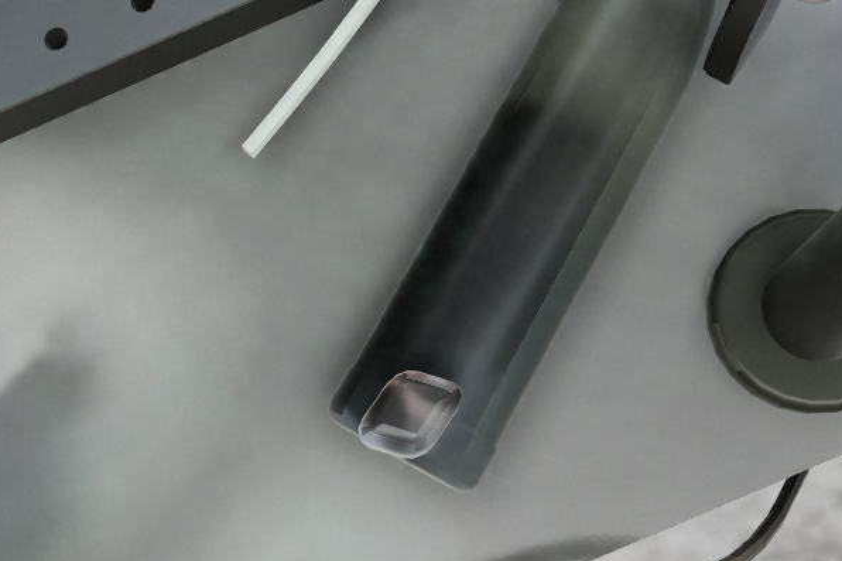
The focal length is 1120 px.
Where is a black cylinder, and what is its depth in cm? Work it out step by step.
Location: (603, 99)
Opposite edges: (458, 179), (598, 253)
Size in the image = √((598 − 458)² + (253 − 179)²) = 158 px
Physical size ≈ 3.8 cm
Distance = focal length × physical size / size in the image = 1120 × 3.8 / 158 = 26.9 cm
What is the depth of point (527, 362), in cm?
25.9
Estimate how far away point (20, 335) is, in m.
0.303
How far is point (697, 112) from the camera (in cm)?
29.6
